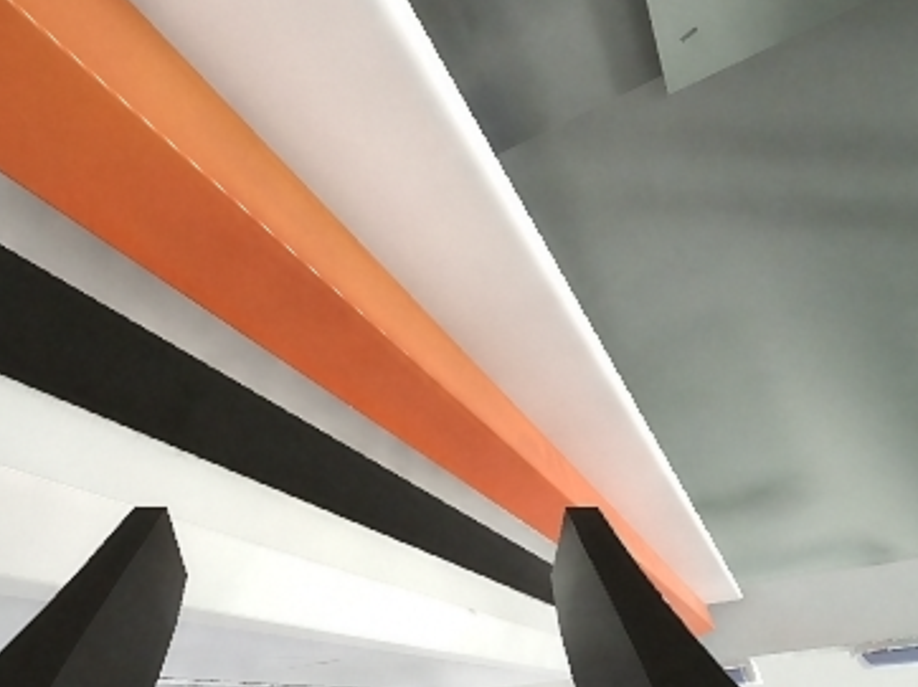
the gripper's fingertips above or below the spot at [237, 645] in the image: above
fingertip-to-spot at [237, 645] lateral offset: 90 mm to the left
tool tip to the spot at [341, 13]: 93 mm
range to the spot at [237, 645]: 368 mm
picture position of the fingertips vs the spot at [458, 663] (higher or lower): higher
